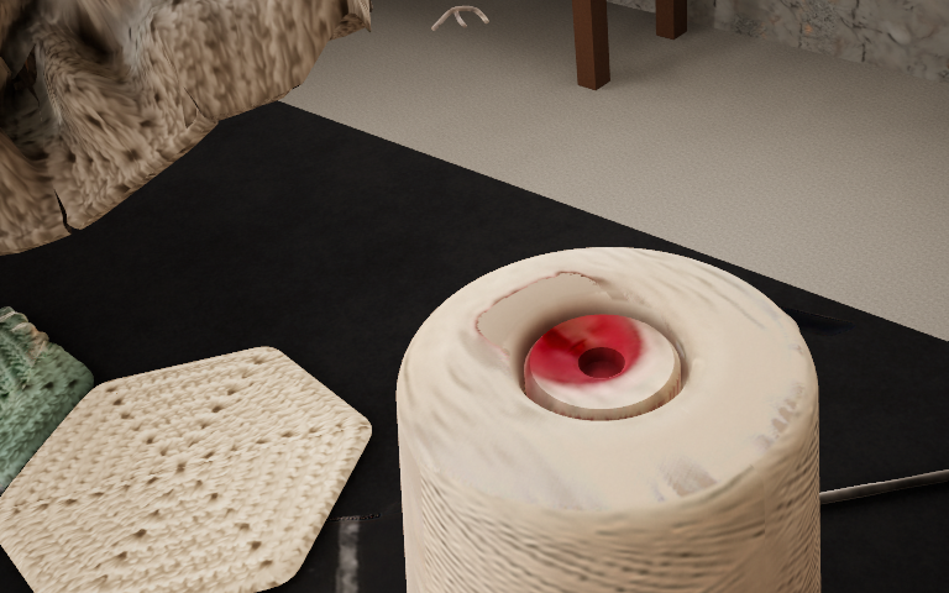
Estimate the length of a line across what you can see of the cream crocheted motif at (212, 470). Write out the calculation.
Actual size ≈ 15.4 cm
Edges: (22, 470), (353, 470)
Size in the image = 353 - 22 = 331 px
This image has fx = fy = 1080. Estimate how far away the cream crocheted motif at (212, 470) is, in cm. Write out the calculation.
Depth = focal length * actual size / size in the image = 1080 * 15.4 / 331 = 50.2 cm
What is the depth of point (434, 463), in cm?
23.2
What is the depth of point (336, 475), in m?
0.462
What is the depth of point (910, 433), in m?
0.448
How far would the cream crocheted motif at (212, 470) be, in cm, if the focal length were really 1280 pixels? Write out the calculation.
Depth = focal length * actual size / size in the image = 1280 * 15.4 / 331 = 59.6 cm
